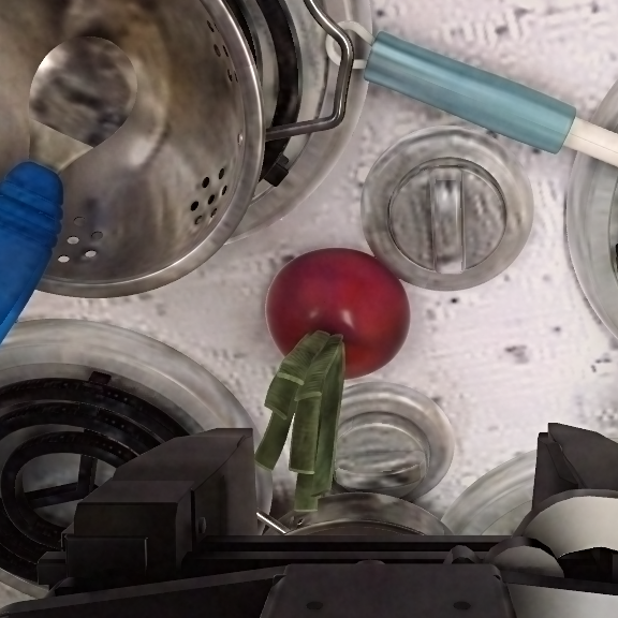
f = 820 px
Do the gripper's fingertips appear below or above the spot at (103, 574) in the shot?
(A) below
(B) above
(B)
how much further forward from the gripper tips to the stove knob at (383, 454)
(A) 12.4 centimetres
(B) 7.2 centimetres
(A)
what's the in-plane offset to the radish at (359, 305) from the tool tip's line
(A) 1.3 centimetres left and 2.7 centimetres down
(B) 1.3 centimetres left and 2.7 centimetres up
(B)
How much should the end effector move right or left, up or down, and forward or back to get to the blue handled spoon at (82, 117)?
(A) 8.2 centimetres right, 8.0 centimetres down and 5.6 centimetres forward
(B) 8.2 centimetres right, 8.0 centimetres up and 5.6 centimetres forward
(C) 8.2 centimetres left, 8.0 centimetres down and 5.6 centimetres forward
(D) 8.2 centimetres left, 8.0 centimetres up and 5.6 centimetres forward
(D)
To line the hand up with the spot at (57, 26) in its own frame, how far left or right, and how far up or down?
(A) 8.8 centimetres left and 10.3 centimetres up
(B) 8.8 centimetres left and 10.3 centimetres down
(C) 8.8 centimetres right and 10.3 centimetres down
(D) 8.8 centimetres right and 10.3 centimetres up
(A)
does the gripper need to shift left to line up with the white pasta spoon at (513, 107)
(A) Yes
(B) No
(B)
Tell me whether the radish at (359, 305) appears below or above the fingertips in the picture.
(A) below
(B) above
(B)
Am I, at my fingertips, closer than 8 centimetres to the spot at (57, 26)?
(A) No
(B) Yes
(A)
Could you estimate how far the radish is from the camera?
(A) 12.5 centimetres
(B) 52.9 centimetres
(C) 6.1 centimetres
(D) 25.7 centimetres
(D)
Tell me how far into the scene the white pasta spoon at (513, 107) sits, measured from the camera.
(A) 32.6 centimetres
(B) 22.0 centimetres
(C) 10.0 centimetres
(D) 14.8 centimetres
(B)
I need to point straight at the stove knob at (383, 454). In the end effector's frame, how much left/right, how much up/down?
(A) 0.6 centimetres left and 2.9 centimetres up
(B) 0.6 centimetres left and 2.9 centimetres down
(B)
